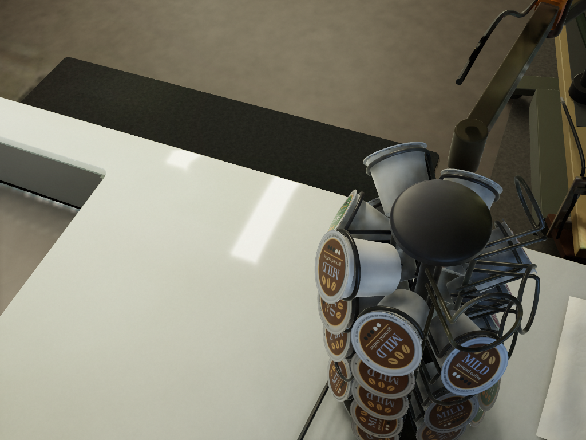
The black pod rack @ (427, 212) — depth in centimeters? Reply in plain English.
Looks like 37.4 cm.
The spot at (363, 427) — depth in centimeters? Reply in plain English.
Looks like 53.5 cm.
The spot at (321, 251) — depth in centimeters? Reply in plain English.
Looks like 39.8 cm.
